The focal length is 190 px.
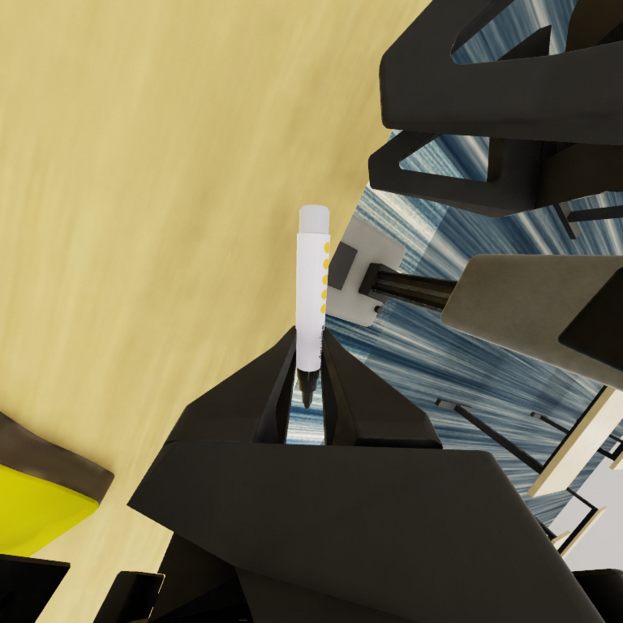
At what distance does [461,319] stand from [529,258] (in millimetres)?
141

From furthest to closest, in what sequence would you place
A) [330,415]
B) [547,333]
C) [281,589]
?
[547,333] → [330,415] → [281,589]

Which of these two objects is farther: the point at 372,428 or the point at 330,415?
the point at 330,415

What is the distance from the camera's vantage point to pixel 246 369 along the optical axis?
2.42 inches

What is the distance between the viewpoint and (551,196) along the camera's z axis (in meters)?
0.082

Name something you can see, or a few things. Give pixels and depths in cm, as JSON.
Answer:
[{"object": "white marker", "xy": [310, 292], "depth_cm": 9.4}]

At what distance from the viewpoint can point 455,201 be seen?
0.095m

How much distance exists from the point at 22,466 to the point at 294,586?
0.203 m

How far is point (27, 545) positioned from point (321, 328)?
247 mm

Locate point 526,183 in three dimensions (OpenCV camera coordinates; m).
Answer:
(0.102, -0.061, 0.088)

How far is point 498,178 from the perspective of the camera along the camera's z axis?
0.090m

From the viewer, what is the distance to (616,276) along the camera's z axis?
0.082 meters

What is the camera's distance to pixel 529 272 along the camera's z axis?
316 mm

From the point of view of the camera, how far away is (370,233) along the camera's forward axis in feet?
2.819

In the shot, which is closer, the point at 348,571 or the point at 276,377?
the point at 348,571

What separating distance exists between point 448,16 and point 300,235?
2.58 inches

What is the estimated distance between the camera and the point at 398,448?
0.038 metres

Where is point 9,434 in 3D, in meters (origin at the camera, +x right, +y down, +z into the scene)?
(-0.188, 0.076, 0.115)
